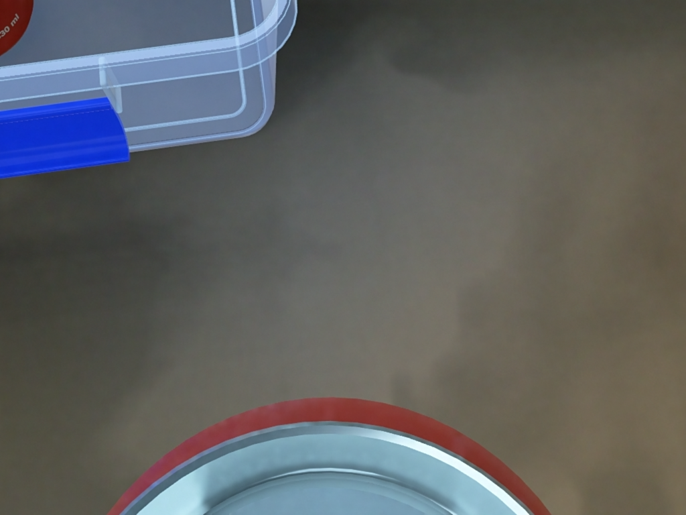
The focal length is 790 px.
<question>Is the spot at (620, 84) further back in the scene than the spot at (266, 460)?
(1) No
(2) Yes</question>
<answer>2</answer>
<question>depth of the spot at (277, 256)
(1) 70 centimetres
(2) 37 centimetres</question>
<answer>2</answer>
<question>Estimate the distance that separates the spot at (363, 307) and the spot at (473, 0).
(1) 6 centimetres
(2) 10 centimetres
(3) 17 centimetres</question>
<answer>3</answer>
